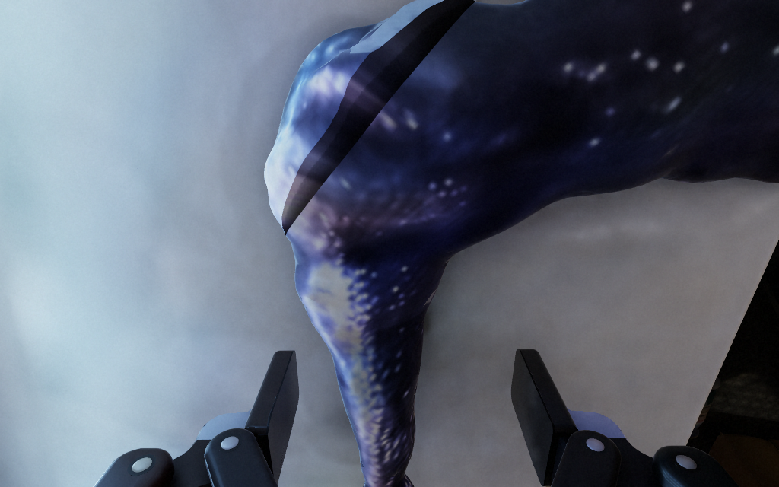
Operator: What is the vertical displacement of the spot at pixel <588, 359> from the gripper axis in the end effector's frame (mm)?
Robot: The spot at pixel <588, 359> is 18 mm down.
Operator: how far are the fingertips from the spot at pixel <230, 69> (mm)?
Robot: 128 mm, roughly.
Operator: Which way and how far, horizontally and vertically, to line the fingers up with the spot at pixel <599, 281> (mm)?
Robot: 80 mm right and 20 mm up to line up with the spot at pixel <599, 281>.
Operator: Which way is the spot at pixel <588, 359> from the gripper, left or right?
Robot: That's right.
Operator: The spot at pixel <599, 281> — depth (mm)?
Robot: I'd say 174 mm.
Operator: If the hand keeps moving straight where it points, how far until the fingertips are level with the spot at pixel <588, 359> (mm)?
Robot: 23 mm in the pointing direction.
